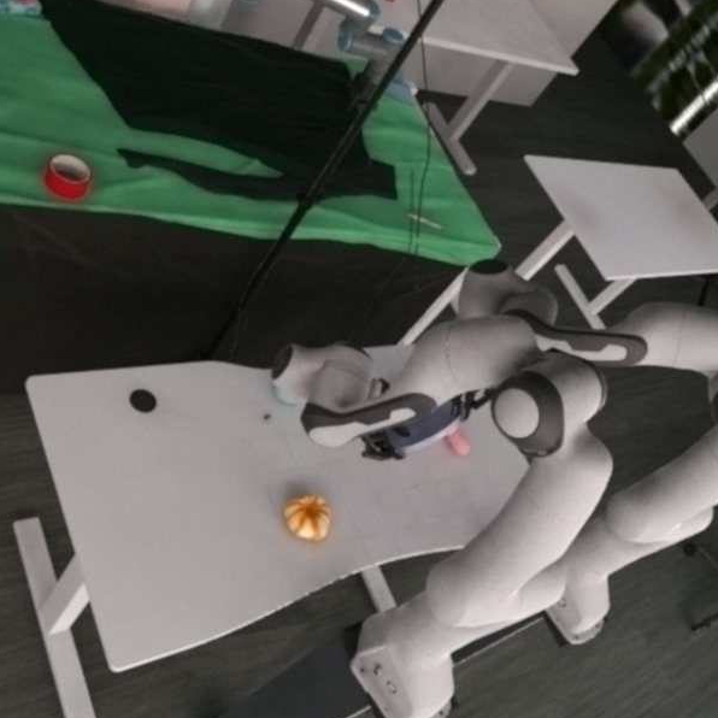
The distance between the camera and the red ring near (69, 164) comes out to 181 cm.
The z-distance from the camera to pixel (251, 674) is 221 cm.
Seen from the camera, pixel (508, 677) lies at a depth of 262 cm.
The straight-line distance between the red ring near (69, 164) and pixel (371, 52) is 94 cm.
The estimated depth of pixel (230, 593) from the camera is 155 cm.
